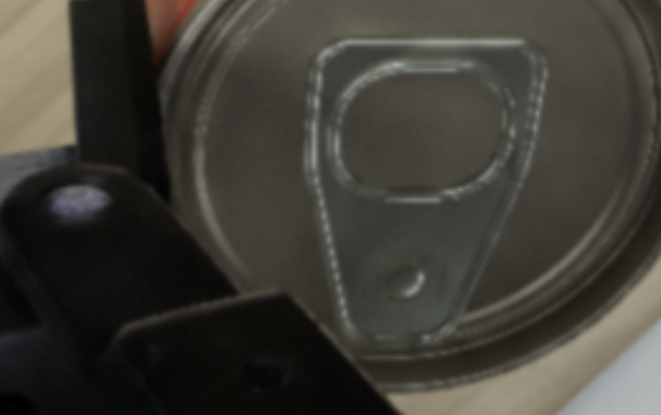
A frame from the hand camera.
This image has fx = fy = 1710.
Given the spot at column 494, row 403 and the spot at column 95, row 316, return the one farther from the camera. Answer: For the spot at column 494, row 403 versus the spot at column 95, row 316, the deeper object is the spot at column 494, row 403.
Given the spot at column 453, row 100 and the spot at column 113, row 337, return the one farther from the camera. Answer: For the spot at column 453, row 100 versus the spot at column 113, row 337, the deeper object is the spot at column 453, row 100.
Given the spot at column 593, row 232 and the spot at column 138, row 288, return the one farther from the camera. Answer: For the spot at column 593, row 232 versus the spot at column 138, row 288, the deeper object is the spot at column 593, row 232.
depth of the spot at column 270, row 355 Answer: The estimated depth of the spot at column 270, row 355 from the camera is 98 millimeters.
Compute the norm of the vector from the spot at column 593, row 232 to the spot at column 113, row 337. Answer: A string stretched from the spot at column 593, row 232 to the spot at column 113, row 337 would measure 78 millimeters.
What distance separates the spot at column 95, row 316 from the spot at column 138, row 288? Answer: distance from the spot at column 95, row 316 to the spot at column 138, row 288 is roughly 4 millimeters
